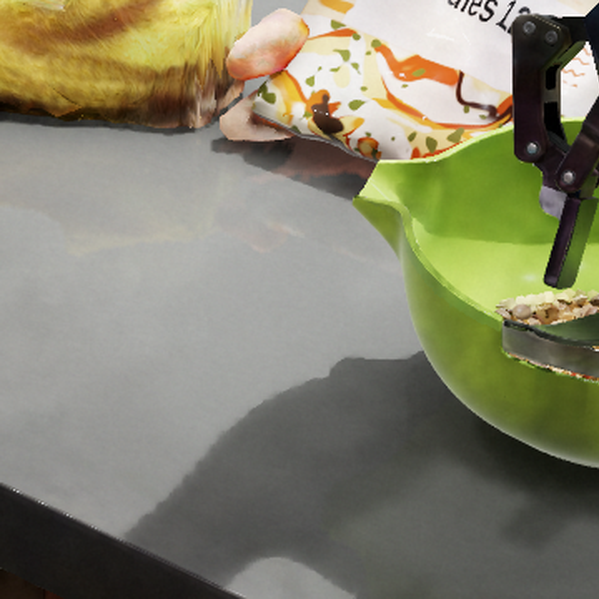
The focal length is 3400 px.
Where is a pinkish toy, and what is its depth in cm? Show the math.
Position in the image: (267, 39)
Endpoints: (233, 78), (302, 17)
Size in the image = sqrt((302 - 233)^2 + (78 - 17)^2) = 92 px
Actual size ≈ 4.2 cm
Distance = focal length * actual size / size in the image = 3400 * 4.2 / 92 = 155.2 cm
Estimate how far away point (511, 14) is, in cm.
157.6
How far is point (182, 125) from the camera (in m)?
1.601
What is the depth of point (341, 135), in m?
1.555
